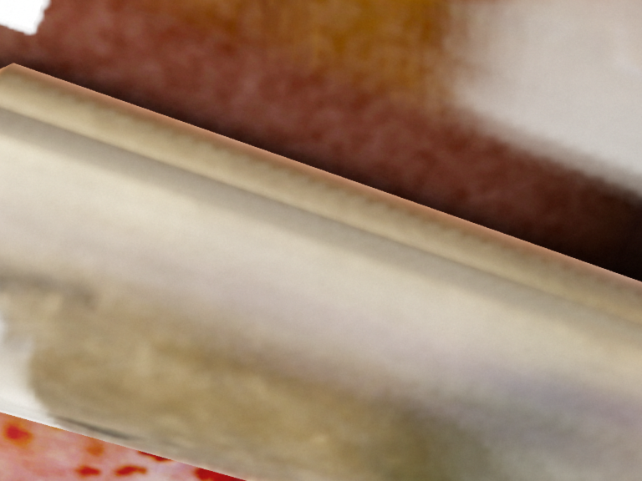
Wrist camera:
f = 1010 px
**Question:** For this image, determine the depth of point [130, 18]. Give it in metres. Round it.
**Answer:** ~0.10 metres

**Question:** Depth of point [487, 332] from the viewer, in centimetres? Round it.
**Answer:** ~9 centimetres

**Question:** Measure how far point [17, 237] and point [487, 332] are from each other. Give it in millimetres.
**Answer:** ~39 millimetres

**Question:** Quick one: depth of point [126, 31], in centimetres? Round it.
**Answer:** ~10 centimetres

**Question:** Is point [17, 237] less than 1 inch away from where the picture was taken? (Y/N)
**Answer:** N

